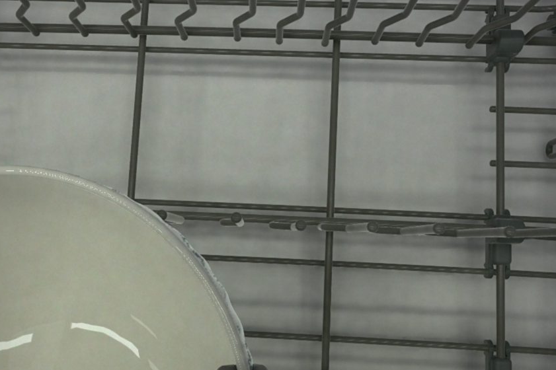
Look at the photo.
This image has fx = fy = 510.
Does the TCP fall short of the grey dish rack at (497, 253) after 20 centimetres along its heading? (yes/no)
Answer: No
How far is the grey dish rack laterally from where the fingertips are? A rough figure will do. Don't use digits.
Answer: Thirteen centimetres right
